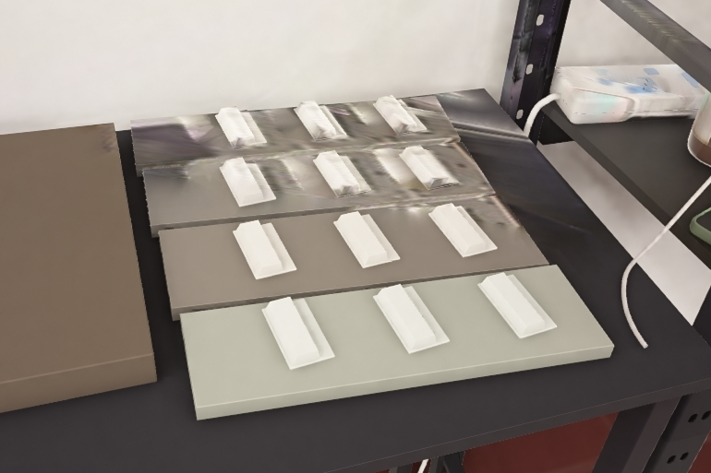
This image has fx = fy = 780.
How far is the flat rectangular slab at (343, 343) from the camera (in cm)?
59.4
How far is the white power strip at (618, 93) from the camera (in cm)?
88.4
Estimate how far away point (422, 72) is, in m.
0.923
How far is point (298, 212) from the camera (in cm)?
68.4
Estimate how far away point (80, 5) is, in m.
0.764
